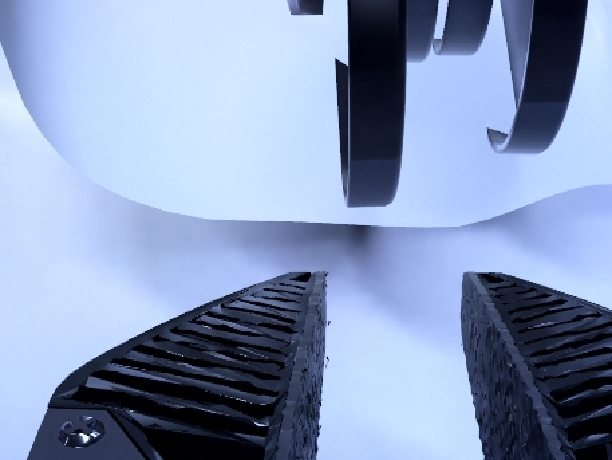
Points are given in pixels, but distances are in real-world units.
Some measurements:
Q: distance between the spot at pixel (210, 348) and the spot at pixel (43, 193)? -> Just about 0.131 m.
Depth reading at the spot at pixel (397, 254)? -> 0.223 m, roughly.
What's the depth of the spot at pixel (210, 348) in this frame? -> It's about 0.120 m away.
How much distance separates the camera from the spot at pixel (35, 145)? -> About 0.251 m.
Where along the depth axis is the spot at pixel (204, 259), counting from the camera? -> Roughly 0.223 m.
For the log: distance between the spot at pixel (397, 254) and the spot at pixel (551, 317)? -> About 0.096 m, straight-line.
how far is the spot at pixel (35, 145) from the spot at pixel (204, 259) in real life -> 0.059 m or so.
